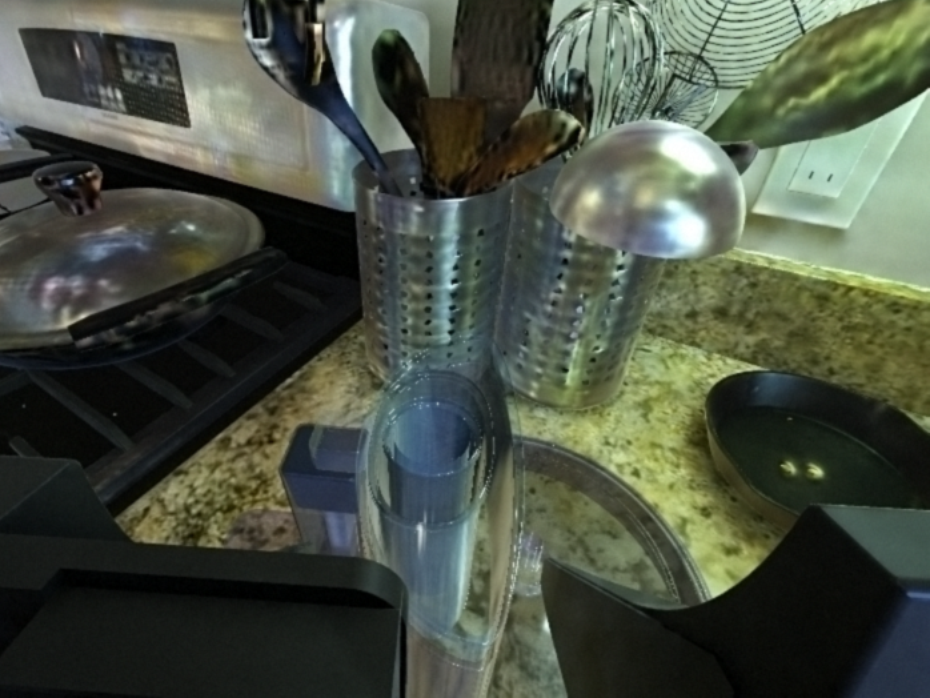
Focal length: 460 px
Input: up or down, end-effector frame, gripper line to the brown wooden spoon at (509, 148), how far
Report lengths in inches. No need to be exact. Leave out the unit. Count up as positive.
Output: 5
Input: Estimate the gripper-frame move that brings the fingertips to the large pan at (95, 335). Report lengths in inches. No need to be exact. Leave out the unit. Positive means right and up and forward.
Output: [-8, 1, 5]
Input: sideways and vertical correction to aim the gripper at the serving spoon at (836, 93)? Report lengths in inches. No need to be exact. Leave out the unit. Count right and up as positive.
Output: [8, 6]
